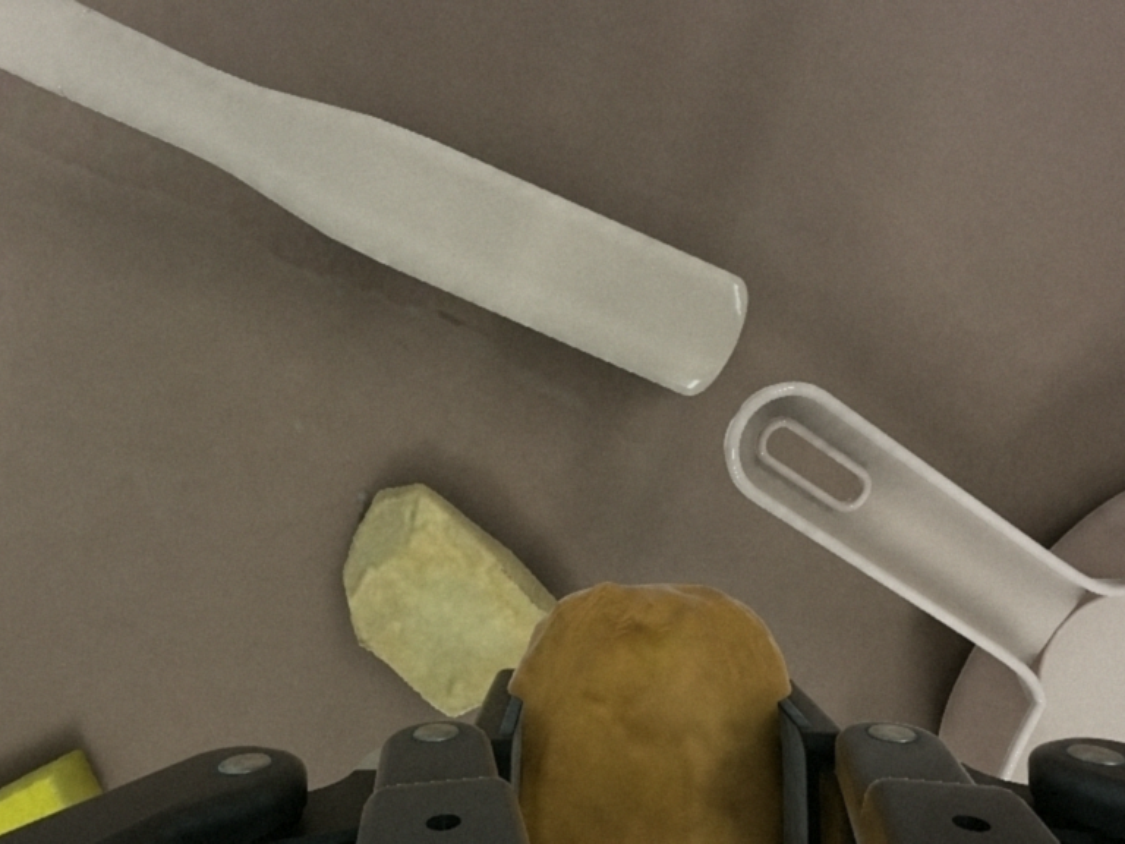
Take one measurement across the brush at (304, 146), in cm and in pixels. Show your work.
True size ≈ 3.0 cm
Endpoints: (279, 204), (323, 104)
Size in pixels = √((323 − 279)² + (204 − 104)²) = 109 px
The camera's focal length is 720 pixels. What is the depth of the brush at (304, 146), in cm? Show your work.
Depth = focal length × true size ÷ size in pixels = 720 × 3.0 ÷ 109 = 19.8 cm
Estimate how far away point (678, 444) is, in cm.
26.3
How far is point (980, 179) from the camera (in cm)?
25.1
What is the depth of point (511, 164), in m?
0.251
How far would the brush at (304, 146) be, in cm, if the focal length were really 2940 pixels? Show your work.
Depth = focal length × true size ÷ size in pixels = 2940 × 3.0 ÷ 109 = 80.9 cm
